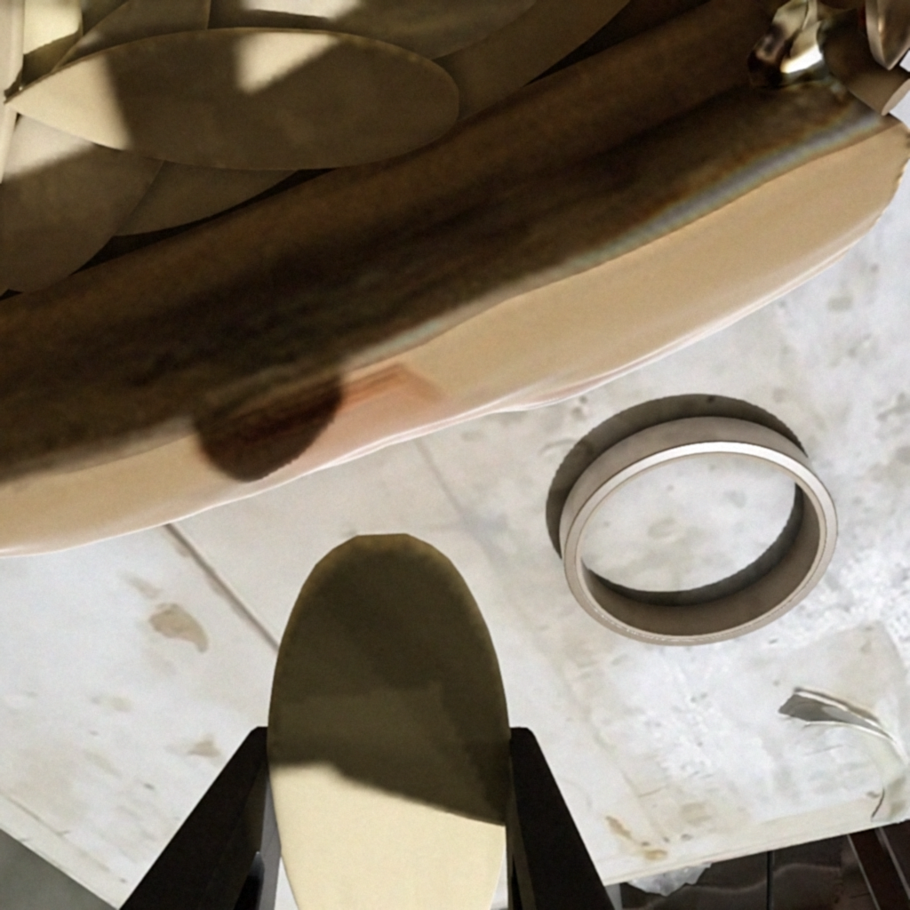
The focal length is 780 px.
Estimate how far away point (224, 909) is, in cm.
8.3
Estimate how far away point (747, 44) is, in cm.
15.7
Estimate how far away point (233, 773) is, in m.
0.094
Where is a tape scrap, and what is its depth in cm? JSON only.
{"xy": [864, 738], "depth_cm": 35.7}
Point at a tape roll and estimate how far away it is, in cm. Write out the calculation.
Location: (601, 484)
Endpoints: (562, 558), (834, 504)
Size in the image = √((834 − 562)² + (558 − 504)²) = 277 px
Actual size ≈ 9.4 cm
Depth = focal length × actual size / size in the image = 780 × 9.4 / 277 = 26.5 cm
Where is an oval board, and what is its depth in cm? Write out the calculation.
Location: (246, 93)
Endpoints: (8, 98), (458, 98)
Size in the image = 458 − 8 = 450 px
Actual size ≈ 10.7 cm
Depth = focal length × actual size / size in the image = 780 × 10.7 / 450 = 18.5 cm
